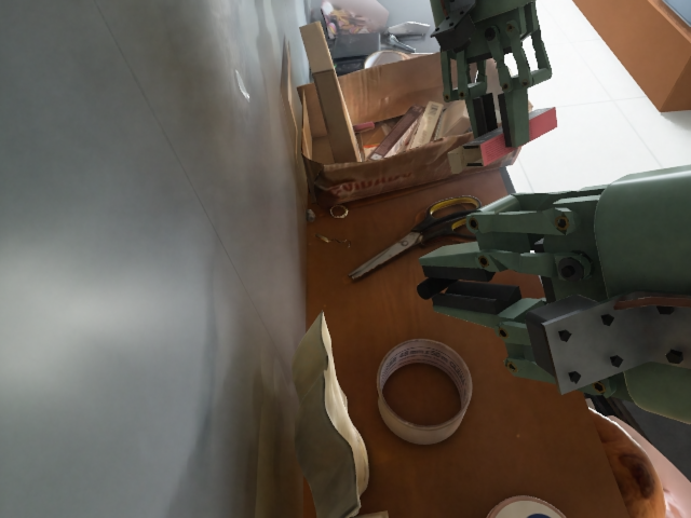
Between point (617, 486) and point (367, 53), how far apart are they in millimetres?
748

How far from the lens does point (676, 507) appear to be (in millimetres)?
460

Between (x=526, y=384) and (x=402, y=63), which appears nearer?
(x=526, y=384)

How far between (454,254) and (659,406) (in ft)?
0.367

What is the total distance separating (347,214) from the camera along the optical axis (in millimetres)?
605

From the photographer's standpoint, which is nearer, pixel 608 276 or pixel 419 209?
pixel 608 276

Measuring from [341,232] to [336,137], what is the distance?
121mm

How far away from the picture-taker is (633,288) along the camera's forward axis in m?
0.156

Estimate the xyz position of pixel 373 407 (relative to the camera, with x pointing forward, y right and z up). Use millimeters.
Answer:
(446, 28, -149)

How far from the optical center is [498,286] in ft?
0.817

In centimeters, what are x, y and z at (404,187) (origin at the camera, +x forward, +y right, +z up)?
(62.4, 8.3, 10.1)

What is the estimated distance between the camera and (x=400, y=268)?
0.546 m

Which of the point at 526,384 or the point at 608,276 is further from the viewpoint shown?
the point at 526,384

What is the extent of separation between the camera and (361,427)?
17.13 inches

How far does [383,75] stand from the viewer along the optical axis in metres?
0.639

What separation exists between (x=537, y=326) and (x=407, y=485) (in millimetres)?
303

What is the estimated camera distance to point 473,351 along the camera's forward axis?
0.475 m
